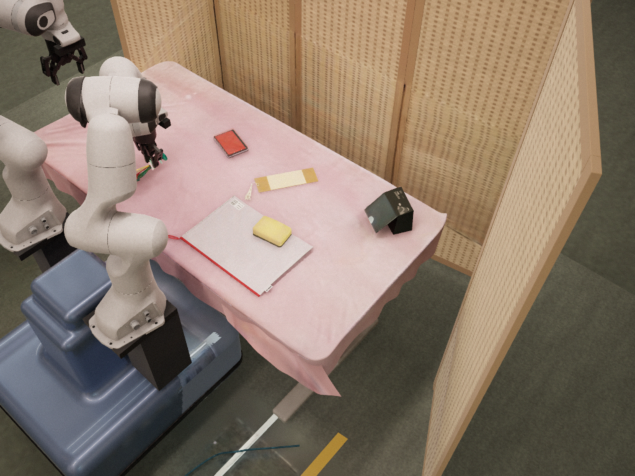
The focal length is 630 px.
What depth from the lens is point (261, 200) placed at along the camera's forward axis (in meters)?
2.122

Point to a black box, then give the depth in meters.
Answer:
(399, 209), 1.995 meters

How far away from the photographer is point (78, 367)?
190.7cm

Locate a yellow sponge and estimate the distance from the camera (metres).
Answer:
(265, 231), 1.987 metres

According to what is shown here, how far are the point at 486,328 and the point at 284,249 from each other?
72.3 cm

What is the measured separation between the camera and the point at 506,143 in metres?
2.214

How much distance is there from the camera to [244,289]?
1.892 metres

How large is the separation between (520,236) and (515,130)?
3.147 ft

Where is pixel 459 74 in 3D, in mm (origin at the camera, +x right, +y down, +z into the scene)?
(482, -558, 2125)

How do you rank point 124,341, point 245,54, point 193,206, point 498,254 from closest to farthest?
point 498,254 < point 124,341 < point 193,206 < point 245,54

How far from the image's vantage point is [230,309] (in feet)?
6.210

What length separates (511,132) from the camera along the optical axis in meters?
2.170

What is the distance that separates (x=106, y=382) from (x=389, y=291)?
970 mm

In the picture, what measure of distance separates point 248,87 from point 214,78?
0.244 m

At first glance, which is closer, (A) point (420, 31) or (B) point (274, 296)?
(B) point (274, 296)

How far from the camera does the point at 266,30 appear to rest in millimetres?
2580

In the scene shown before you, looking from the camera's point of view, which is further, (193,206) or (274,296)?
(193,206)

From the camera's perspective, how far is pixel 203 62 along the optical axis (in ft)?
9.898

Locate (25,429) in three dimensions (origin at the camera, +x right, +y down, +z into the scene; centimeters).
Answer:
(-93.3, 61.2, 199.4)

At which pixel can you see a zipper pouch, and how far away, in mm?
(216,231), 2027 mm
